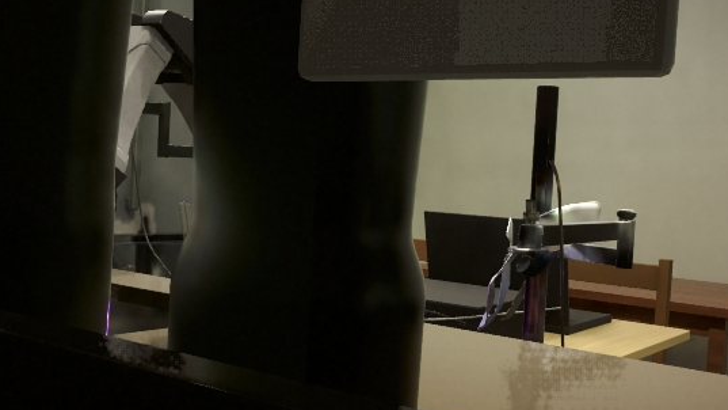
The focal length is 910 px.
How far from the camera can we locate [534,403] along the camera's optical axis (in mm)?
618

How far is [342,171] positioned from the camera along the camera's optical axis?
31.6 centimetres

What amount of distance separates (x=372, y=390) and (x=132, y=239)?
2647 mm

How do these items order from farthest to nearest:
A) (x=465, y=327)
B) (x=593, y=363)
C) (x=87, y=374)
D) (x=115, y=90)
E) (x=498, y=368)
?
(x=465, y=327), (x=593, y=363), (x=498, y=368), (x=115, y=90), (x=87, y=374)

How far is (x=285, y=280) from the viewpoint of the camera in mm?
310

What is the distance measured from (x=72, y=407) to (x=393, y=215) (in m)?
0.144

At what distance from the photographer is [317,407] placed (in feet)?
0.593

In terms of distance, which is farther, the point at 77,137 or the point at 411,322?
the point at 77,137

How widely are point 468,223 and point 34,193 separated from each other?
1.688 meters

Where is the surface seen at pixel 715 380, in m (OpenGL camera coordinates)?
(0.283, -0.142, -0.731)

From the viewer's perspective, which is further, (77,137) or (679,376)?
(679,376)

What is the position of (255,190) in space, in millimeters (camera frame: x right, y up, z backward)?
(-38, 5, -317)

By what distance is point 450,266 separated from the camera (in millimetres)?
2147

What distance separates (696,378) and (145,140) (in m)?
2.300

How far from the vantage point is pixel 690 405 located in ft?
2.103

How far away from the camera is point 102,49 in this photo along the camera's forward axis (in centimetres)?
46.7

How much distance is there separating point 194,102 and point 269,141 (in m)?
0.045

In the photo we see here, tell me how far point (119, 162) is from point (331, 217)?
80.4cm

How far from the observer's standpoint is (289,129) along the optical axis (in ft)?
1.025

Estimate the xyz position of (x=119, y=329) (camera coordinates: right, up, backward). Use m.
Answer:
(-0.292, -0.149, -1.097)

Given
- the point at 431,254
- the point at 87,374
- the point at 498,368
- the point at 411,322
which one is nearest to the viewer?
the point at 87,374

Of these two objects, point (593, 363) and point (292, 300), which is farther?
point (593, 363)

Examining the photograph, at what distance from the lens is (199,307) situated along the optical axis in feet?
1.053
